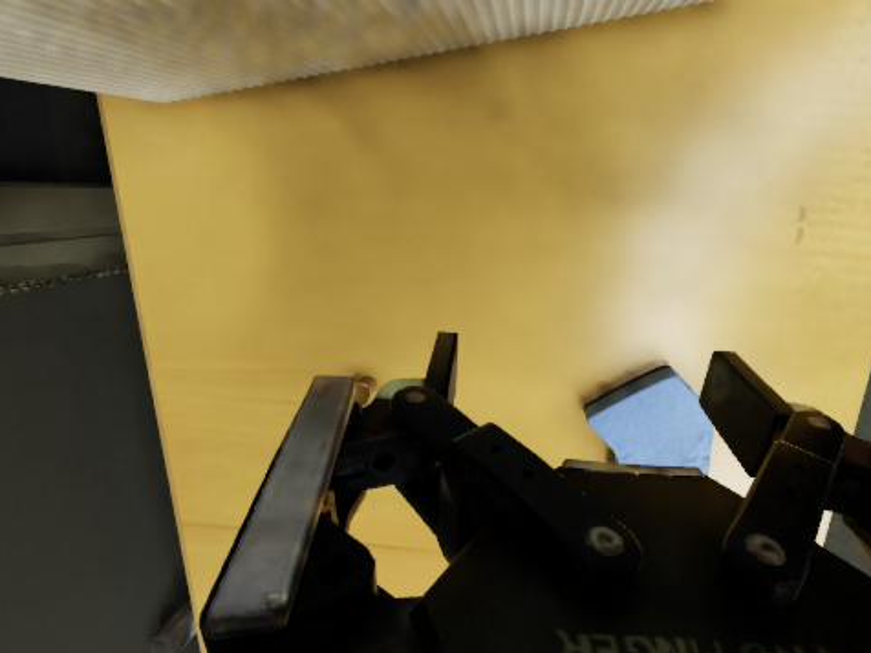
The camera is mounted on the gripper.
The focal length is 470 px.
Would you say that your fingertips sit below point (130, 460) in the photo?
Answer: no
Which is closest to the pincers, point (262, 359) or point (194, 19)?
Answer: point (194, 19)
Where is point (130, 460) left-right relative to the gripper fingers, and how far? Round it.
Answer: 31 centimeters left
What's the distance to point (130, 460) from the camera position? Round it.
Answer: about 36 centimeters
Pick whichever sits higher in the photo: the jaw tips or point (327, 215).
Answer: point (327, 215)
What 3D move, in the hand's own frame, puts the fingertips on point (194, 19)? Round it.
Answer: 13 centimeters left, 11 centimeters up and 3 centimeters forward
